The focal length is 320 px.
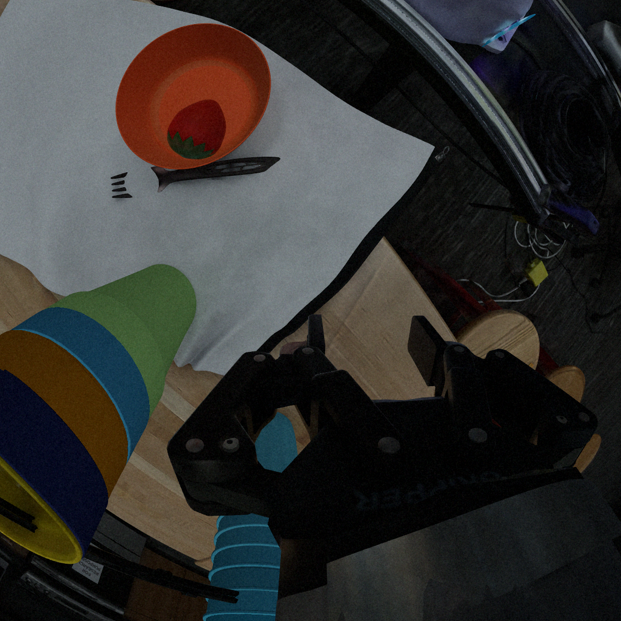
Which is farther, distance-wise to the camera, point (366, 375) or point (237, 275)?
point (366, 375)

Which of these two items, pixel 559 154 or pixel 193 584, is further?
pixel 559 154

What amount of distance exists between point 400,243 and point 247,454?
4.217ft

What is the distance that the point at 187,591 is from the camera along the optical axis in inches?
4.64

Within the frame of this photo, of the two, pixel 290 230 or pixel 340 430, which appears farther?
pixel 290 230

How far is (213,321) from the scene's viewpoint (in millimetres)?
271

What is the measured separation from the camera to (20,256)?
0.24 m

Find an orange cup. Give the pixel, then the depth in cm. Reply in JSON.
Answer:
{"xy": [61, 395], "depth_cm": 8.3}

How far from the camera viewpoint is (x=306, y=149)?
0.24 m

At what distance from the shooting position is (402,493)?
63mm

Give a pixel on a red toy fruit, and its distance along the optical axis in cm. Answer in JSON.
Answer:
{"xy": [200, 135], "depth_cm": 18.9}

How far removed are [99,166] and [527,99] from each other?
46.7cm

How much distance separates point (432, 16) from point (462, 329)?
62.2cm

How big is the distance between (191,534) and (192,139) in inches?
22.02

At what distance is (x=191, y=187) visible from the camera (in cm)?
23.9

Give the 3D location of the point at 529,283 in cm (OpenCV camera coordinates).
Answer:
(100.7, -12.3, 120.7)

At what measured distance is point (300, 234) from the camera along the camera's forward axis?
26.2 centimetres

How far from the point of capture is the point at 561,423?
0.07 m

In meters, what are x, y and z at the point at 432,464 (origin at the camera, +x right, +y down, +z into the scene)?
(0.031, 0.039, 0.070)

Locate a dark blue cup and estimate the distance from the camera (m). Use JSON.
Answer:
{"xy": [4, 397], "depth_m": 0.063}
